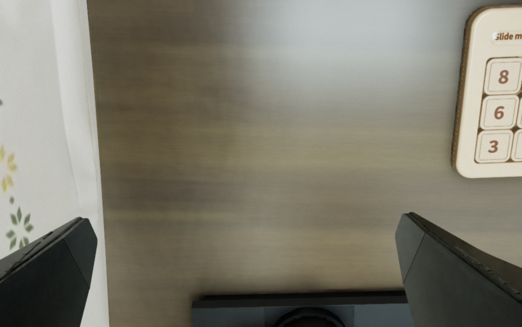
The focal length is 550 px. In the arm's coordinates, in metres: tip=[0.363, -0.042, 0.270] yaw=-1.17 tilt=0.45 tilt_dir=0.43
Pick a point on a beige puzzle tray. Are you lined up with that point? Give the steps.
Beige puzzle tray: at (504, 35)
Spot straight below the gripper: (255, 18)
Gap right in the picture ≈ 0.182 m
Gap up in the picture ≈ -0.011 m
Picture right, in the arm's axes = (cos(yaw), sin(yaw)) = (cos(-1.17), sin(-1.17)) = (0.390, -0.921)
Picture up, in the arm's axes = (-sin(yaw), cos(yaw)) = (0.921, 0.390)
Move = gap right * picture right + gap up * picture up = 0.182 * (0.390, -0.921) + (-0.011) * (0.921, 0.390) = (0.061, -0.172) m
Goal = tip + move = (0.363, -0.042) + (0.061, -0.172) = (0.424, -0.214) m
Distance to move = sqrt(0.061^2 + (-0.172)^2) = 0.182 m
Lined up (within 0.02 m)? 0.182 >= 0.02, so no
